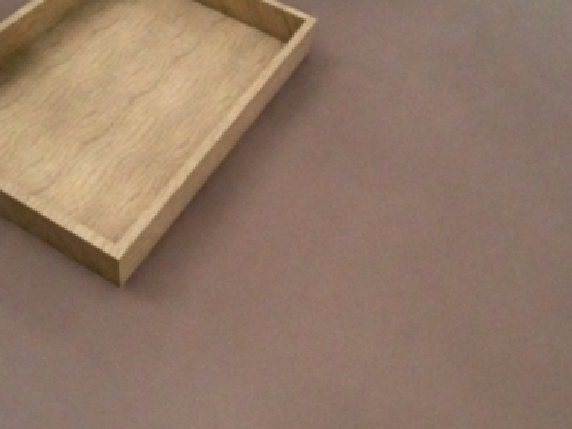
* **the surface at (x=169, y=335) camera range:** 41.8 centimetres
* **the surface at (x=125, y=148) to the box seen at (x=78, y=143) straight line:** 3.7 centimetres
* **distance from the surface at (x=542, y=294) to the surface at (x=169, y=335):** 27.7 centimetres
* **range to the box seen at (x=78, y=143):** 48.6 centimetres
